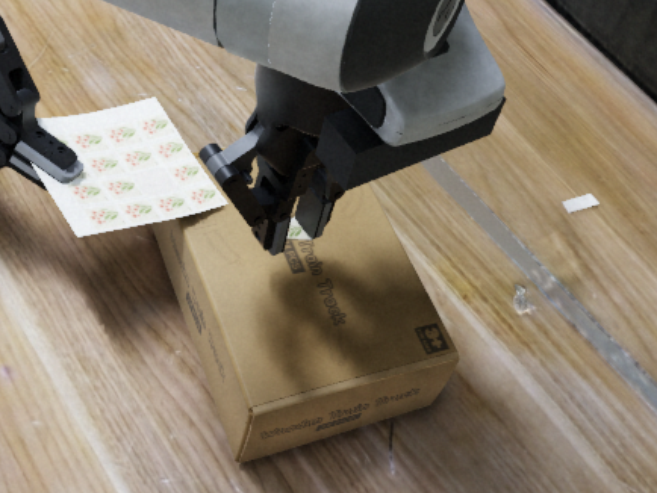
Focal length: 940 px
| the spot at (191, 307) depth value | 64.1 cm |
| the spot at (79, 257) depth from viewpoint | 68.3 cm |
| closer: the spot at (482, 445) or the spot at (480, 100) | The spot at (480, 100) |
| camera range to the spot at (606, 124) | 88.2 cm |
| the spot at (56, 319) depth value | 64.9 cm |
